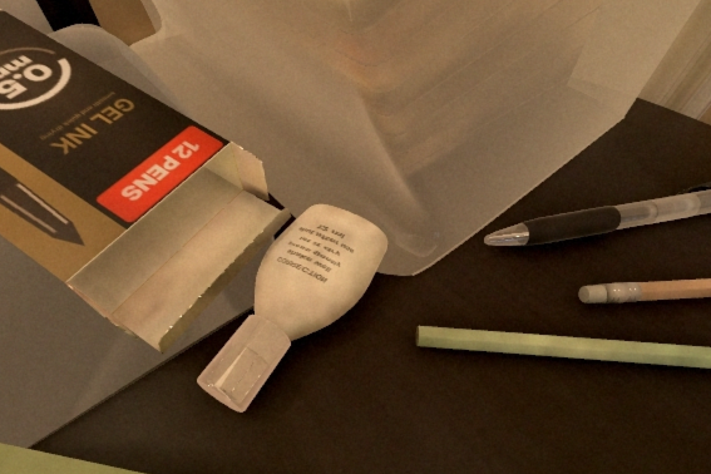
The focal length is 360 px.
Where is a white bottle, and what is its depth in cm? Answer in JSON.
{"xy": [309, 252], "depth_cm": 12.1}
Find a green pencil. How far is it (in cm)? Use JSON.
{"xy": [522, 345], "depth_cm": 11.7}
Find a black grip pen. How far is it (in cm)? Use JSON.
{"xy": [638, 212], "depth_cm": 14.8}
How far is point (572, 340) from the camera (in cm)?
11.8
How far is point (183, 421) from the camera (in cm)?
11.0
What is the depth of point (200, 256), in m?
0.13
